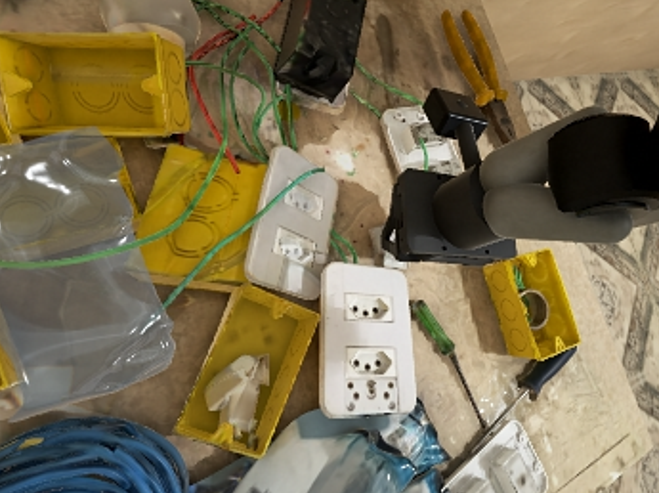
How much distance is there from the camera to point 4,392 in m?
0.304

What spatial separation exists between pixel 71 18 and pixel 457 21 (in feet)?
1.414

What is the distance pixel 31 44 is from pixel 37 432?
26.6cm

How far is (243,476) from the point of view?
0.997ft

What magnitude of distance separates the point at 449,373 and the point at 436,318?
5.6cm

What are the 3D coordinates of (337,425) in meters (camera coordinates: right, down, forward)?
(0.011, 0.143, 0.337)

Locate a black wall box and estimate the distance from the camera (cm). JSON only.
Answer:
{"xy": [327, 14], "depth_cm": 38.7}

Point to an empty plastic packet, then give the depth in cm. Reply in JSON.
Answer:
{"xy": [62, 348], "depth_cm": 27.0}

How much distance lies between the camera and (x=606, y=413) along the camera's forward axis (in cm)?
46.4

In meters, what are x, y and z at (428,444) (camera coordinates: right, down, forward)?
(0.094, 0.177, 0.368)

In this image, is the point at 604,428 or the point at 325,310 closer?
the point at 325,310

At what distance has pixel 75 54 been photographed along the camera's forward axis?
33.0 centimetres

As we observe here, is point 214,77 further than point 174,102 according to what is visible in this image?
Yes

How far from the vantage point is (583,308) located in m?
0.487

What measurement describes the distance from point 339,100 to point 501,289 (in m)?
0.266

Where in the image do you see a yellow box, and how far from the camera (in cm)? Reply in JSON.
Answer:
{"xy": [67, 92], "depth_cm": 33.9}

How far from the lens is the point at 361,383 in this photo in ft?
1.068

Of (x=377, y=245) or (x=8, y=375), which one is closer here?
(x=8, y=375)

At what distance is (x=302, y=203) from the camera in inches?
14.94

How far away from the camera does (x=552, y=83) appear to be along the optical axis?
5.548 ft

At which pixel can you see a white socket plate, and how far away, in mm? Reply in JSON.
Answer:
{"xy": [497, 472], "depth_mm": 392}
